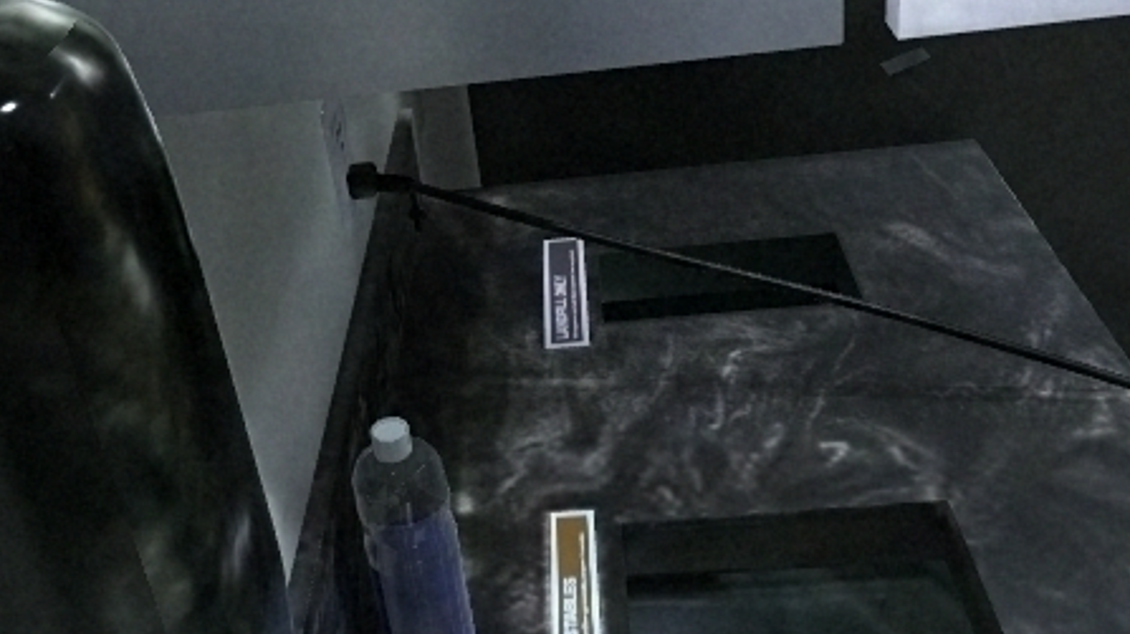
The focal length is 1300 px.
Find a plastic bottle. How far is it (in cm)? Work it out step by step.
Location: (388, 493)
Edge pixels: (369, 567), (459, 550)
Size in pixels = sqrt((459 - 369)**2 + (567 - 550)**2) = 92 px
True size ~ 5.7 cm
Depth = focal length * true size / size in pixels = 1300 * 5.7 / 92 = 80.5 cm
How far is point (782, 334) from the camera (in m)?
1.124
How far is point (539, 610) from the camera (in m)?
0.882
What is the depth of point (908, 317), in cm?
100.7
